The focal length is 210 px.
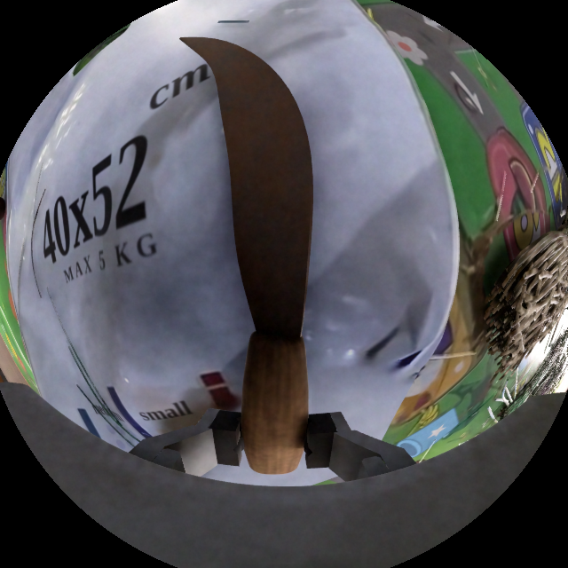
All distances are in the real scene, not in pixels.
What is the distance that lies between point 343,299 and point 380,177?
0.159ft

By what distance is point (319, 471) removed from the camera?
5.46 inches

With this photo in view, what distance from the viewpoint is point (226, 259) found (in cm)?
7.4

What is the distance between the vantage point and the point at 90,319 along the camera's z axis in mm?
94

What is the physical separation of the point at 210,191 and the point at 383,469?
3.85 inches

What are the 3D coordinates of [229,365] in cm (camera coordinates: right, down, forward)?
(-2.8, 4.2, 10.0)

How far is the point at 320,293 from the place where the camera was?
7.8 cm

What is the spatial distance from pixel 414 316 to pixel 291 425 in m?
0.067

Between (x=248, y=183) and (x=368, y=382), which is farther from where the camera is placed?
(x=368, y=382)

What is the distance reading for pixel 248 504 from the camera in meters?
0.020

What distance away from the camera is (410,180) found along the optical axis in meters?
0.063

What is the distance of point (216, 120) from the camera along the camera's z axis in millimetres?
61

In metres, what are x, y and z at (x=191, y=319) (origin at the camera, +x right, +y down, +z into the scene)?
(-0.042, 0.016, 0.088)

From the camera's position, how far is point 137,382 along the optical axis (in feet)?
0.299

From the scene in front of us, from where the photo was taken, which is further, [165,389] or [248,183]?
[165,389]

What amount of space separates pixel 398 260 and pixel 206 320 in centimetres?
8.4

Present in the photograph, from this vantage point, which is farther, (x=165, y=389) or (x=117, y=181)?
(x=165, y=389)
